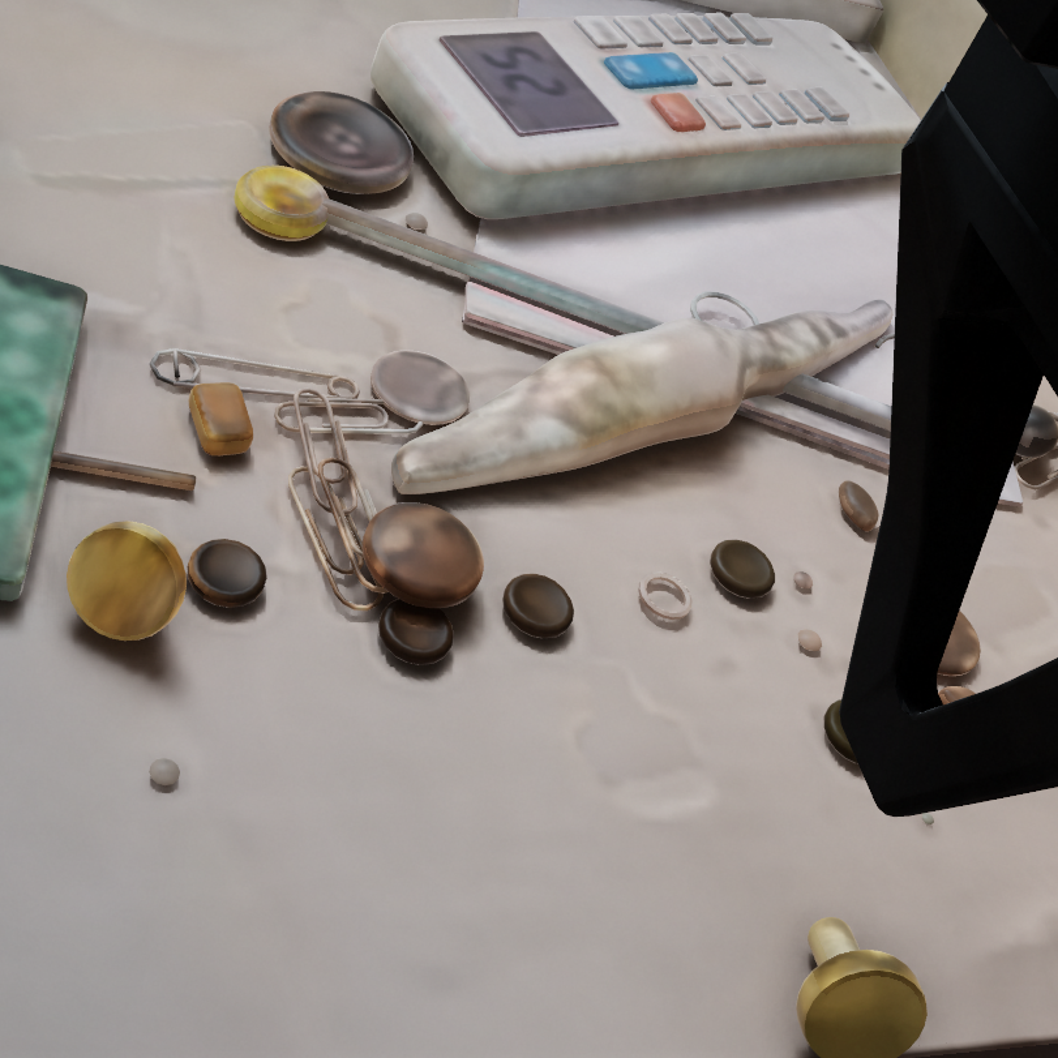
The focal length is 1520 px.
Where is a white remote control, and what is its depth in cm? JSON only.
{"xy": [517, 142], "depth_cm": 32.8}
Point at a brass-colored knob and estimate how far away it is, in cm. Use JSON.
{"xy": [885, 1012], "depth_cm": 21.1}
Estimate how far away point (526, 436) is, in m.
0.28
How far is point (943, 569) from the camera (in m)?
0.17
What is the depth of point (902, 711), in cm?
17.2
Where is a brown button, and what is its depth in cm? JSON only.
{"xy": [435, 547], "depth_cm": 25.1}
